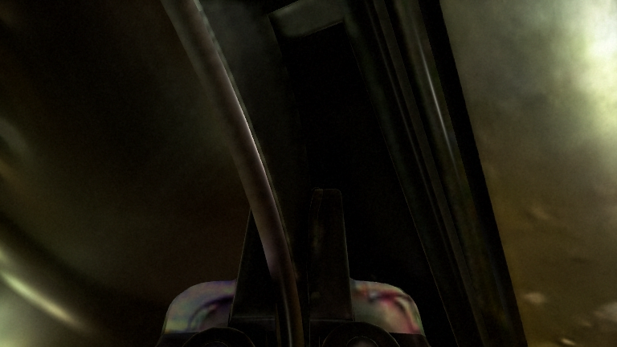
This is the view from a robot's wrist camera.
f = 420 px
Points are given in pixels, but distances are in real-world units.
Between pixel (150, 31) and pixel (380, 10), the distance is 2.5 in.
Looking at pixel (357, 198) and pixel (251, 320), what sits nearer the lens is pixel (251, 320).
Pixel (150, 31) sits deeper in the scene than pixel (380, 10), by 0.8 in.
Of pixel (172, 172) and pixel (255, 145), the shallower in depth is pixel (255, 145).
